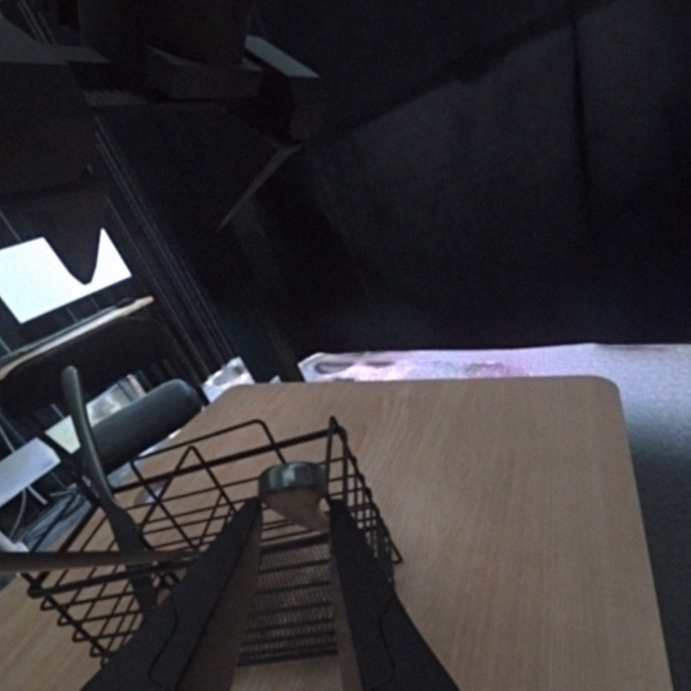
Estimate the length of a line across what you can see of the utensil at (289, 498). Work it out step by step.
Real span ≈ 1.6 cm
Endpoints: (261, 501), (323, 496)
Span in the image = √((323 - 261)² + (501 - 496)²) = 62 px
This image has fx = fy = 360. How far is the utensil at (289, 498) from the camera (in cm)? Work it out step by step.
Depth = focal length · real span / span in the image = 360 · 1.6 / 62 = 9.3 cm
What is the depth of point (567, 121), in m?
0.900
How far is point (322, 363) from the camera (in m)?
2.097
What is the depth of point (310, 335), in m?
1.751
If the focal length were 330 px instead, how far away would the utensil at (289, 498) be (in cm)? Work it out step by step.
Depth = focal length · real span / span in the image = 330 · 1.6 / 62 = 8.5 cm
